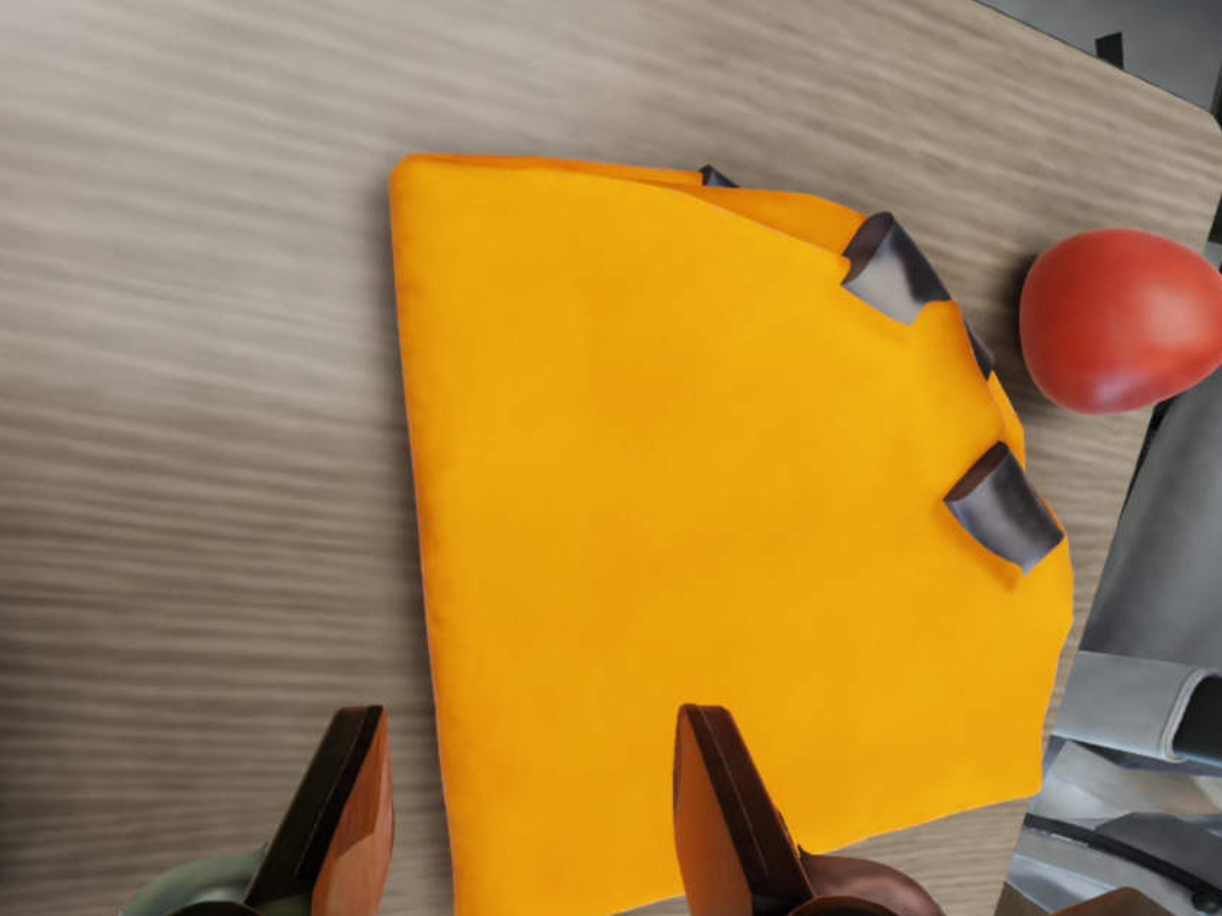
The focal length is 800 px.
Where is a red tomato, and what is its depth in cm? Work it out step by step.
Pixel: (1142, 305)
Edge pixels: (1128, 229), (1128, 412)
Size in pixels = 412 - 229 = 183 px
Actual size ~ 3.9 cm
Distance = focal length * actual size / size in pixels = 800 * 3.9 / 183 = 17.0 cm
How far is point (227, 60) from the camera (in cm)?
12.6
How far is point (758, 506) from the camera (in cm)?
15.8
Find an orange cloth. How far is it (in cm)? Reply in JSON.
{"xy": [803, 409], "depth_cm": 15.5}
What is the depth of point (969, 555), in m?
0.18
